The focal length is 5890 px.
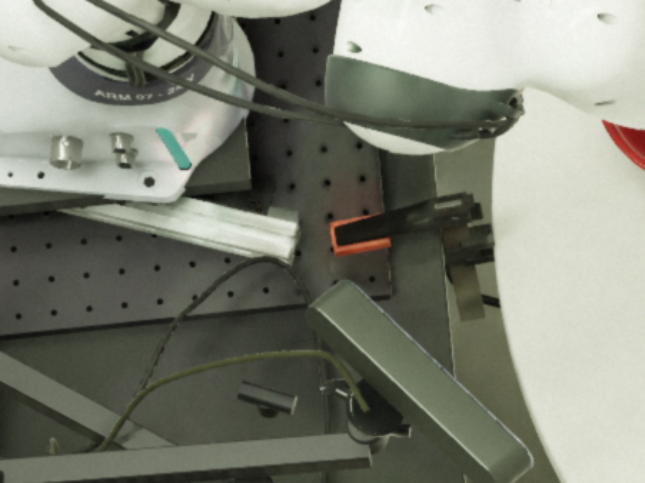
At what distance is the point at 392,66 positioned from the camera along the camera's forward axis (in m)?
3.620

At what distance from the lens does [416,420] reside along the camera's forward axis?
377.7cm

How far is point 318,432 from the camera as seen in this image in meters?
4.185

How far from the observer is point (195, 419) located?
4194 millimetres

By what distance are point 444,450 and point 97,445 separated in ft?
1.256

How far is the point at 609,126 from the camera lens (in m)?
4.221

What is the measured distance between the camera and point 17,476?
3.887m

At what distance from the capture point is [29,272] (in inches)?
166.34

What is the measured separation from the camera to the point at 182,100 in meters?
4.119

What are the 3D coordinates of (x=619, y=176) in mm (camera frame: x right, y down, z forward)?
(216, -47, 4274)

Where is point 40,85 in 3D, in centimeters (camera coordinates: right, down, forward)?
(-19.7, -11.0, 412.7)

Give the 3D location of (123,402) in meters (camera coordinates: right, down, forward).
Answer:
(-0.142, 0.115, 4.202)

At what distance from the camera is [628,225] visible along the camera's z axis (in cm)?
426.1
